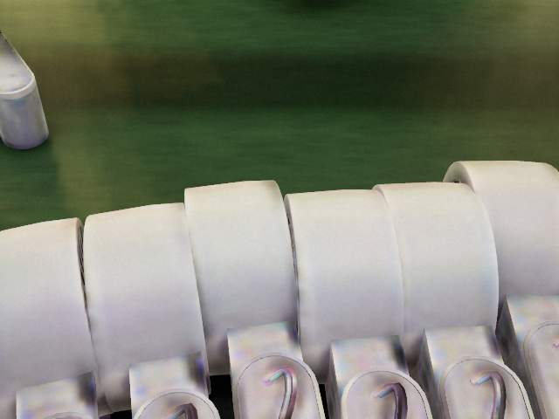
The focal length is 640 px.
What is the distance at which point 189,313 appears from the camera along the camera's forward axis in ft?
0.62

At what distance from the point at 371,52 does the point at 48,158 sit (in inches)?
8.76

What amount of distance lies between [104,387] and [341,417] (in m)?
0.07

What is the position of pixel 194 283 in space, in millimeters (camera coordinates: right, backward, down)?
(-25, -190, 22)

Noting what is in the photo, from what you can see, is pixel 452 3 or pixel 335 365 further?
pixel 452 3

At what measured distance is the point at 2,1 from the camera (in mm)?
494

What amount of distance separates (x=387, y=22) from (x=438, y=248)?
0.31 meters

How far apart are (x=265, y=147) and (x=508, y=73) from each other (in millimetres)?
177

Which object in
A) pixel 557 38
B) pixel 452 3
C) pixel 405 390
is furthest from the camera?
pixel 452 3

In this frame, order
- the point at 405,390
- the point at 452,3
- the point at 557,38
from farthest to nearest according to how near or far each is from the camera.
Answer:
the point at 452,3, the point at 557,38, the point at 405,390

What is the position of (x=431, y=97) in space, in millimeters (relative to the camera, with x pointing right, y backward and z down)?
(94, -391, -69)

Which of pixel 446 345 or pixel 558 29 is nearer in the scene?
pixel 446 345

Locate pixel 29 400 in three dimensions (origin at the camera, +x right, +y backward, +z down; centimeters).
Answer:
(-7.0, -17.9, 5.4)

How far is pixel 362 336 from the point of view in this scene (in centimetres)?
19.5

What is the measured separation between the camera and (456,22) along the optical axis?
0.47 meters

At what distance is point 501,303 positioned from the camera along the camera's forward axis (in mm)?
210

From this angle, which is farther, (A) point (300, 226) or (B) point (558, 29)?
(B) point (558, 29)

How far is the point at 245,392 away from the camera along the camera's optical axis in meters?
0.18

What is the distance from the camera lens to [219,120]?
37.1 cm

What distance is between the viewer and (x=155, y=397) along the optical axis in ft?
0.58

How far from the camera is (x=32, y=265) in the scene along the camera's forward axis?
0.19 metres

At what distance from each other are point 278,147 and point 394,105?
0.270ft

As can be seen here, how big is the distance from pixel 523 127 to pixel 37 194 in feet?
0.89
